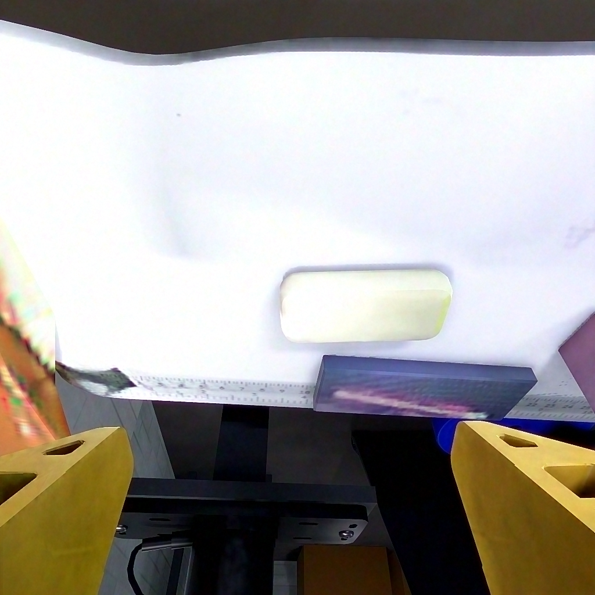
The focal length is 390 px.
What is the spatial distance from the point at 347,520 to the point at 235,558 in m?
0.084

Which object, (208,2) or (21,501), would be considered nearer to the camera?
(21,501)

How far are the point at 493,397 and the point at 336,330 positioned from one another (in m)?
0.095

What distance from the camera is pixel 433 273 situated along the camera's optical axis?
13.5cm

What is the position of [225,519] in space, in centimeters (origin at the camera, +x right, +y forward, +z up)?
(-5.1, 28.3, -15.9)

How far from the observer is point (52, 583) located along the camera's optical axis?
0.213ft

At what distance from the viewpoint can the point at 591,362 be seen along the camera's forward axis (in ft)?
0.508

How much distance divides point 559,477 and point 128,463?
89 mm

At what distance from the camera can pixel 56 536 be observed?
6.6 centimetres

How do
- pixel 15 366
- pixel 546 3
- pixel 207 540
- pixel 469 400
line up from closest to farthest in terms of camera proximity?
pixel 546 3
pixel 15 366
pixel 469 400
pixel 207 540

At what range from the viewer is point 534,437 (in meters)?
0.078

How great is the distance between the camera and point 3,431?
7.42 inches

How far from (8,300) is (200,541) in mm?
227

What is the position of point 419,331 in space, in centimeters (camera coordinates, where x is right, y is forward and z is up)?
(4.5, 14.5, -1.2)

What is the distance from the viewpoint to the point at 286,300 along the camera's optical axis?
5.29 inches

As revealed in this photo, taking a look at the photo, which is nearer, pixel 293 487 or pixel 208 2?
pixel 208 2

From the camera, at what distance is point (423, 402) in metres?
0.189
